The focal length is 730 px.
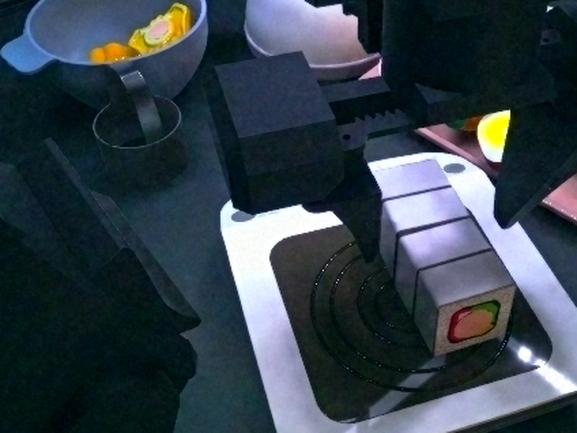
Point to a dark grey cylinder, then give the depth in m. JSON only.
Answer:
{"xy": [119, 123], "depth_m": 0.488}

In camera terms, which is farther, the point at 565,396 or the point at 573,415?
the point at 573,415

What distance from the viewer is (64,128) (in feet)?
1.69

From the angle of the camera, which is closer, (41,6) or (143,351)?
(143,351)

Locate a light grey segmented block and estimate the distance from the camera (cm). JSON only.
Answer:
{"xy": [414, 211], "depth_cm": 34.0}

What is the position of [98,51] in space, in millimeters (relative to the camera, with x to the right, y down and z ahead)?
(-137, -120, 543)

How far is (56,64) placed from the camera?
478mm

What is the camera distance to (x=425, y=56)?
241 mm

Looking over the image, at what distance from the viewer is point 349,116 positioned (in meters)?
0.27

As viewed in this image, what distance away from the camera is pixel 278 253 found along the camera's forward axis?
37.7cm

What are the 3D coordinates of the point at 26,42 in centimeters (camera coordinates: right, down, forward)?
(-16.8, -11.2, 48.7)

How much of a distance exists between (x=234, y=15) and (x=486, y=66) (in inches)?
15.91

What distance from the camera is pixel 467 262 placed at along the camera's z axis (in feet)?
1.04

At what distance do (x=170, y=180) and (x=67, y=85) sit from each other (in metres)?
0.10

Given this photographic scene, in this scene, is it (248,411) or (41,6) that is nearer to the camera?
(248,411)

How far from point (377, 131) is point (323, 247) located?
0.420ft

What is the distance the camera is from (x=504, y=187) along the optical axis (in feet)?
1.08

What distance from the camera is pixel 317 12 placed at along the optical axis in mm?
509
